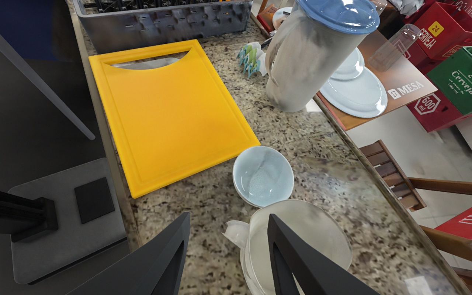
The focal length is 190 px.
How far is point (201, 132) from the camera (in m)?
0.46
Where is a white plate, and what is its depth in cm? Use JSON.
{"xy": [363, 104], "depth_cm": 60.9}
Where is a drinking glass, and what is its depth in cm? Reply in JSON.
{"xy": [388, 59], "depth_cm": 68.5}
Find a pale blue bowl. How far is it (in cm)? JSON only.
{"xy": [252, 169], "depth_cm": 44.5}
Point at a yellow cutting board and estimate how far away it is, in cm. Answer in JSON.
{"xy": [155, 109], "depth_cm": 46.5}
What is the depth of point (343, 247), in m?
0.27
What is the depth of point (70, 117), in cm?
110.7
